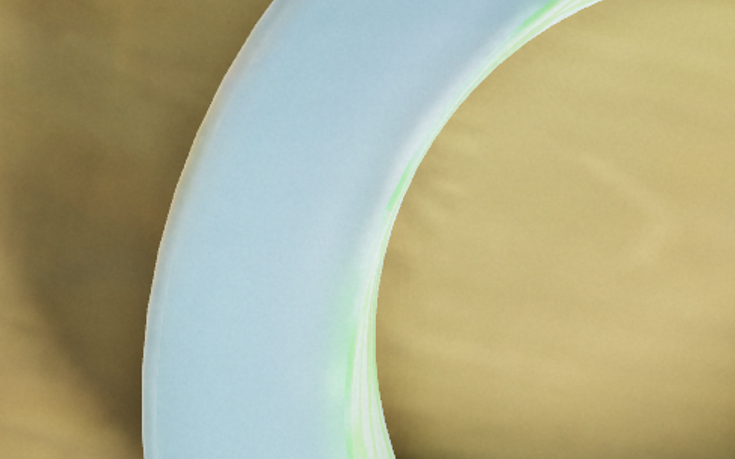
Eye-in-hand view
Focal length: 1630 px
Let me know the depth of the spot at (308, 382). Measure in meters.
roughly 0.117 m
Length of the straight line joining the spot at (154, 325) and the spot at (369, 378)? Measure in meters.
roughly 0.033 m
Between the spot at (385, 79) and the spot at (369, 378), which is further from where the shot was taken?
the spot at (369, 378)
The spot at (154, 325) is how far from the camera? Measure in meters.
roughly 0.119 m
